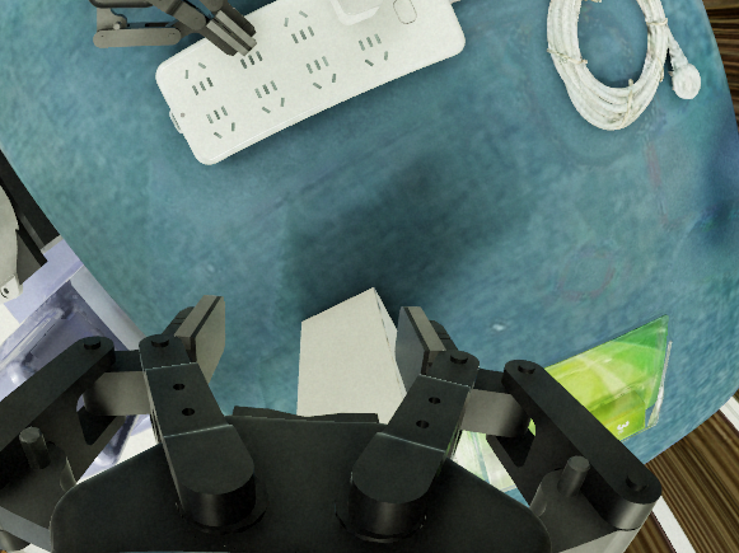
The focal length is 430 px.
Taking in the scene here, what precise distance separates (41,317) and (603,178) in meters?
0.748

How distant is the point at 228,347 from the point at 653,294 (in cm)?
50.0

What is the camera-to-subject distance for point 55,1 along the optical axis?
0.805 ft

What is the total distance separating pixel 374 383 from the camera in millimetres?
295

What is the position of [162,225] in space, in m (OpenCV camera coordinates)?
(-0.188, -0.045, 0.353)

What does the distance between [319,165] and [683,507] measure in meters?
1.286

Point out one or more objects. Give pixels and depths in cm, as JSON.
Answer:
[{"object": "white power strip", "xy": [290, 47], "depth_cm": 27.4}, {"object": "white plug", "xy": [356, 4], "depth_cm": 22.3}, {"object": "coiled white power cord", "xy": [561, 52], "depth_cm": 30.3}]

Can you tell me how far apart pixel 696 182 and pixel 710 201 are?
0.043 m

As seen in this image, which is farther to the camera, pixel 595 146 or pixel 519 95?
pixel 595 146

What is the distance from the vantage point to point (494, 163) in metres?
0.360

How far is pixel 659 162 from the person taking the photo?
0.374m

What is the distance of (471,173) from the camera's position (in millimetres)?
362

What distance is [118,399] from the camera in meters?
0.096

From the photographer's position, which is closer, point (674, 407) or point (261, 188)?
point (261, 188)

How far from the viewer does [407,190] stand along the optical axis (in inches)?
14.29

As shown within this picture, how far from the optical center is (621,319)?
0.460 m

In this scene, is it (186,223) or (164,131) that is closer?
(164,131)

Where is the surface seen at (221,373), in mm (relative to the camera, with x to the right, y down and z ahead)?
(-157, 106, 432)
